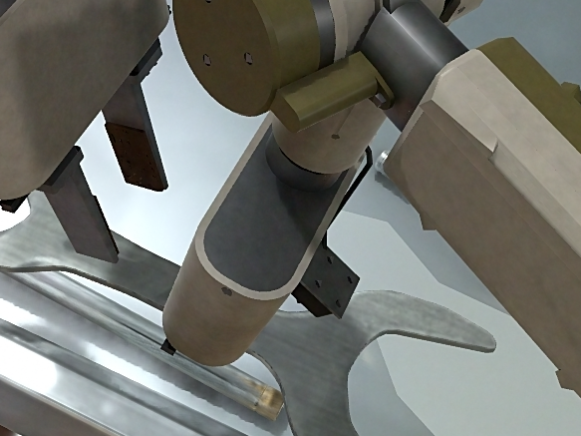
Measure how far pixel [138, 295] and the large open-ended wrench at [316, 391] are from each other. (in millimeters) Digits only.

117

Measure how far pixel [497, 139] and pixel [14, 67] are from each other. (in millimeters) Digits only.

223

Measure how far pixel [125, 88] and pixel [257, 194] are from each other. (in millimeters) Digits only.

126

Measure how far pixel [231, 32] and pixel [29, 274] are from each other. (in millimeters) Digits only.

442

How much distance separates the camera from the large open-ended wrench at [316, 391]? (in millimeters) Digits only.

566

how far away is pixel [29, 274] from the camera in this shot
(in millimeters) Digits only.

689

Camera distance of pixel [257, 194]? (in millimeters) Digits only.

433

